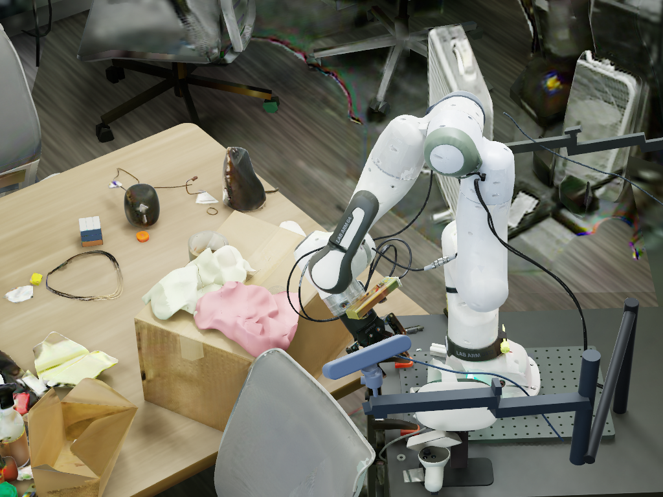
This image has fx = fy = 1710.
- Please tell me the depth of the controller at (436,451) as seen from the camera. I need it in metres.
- 3.64m.
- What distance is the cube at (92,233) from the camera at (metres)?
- 4.57m.
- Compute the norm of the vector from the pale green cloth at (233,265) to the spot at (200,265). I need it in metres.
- 0.09m.
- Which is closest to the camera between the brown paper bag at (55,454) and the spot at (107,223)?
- The brown paper bag at (55,454).
